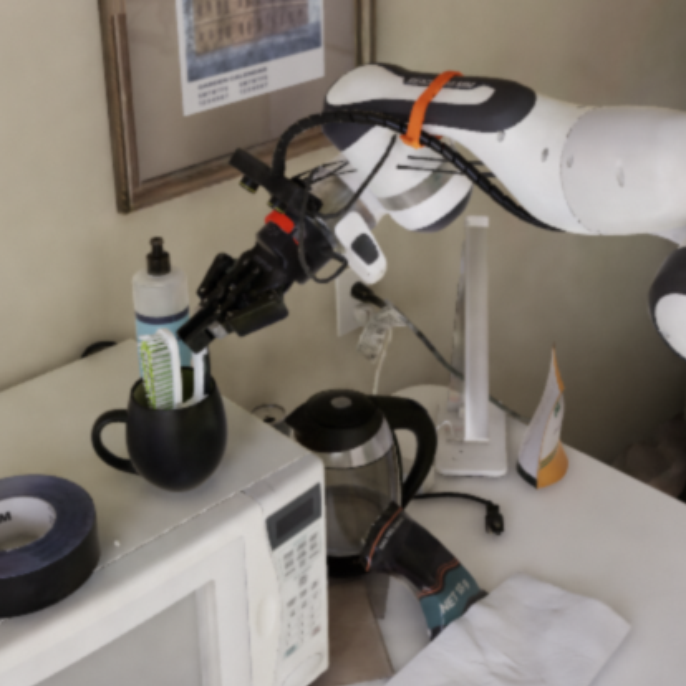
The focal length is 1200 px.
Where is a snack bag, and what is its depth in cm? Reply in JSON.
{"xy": [436, 587], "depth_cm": 149.2}
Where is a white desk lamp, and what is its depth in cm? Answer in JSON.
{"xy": [466, 358], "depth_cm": 168.3}
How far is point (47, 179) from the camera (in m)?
1.435
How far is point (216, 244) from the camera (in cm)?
165.9
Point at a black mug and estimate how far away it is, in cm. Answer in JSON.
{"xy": [198, 453], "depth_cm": 123.2}
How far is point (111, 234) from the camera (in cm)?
152.5
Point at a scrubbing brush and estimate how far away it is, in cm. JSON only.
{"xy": [156, 385], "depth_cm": 121.3}
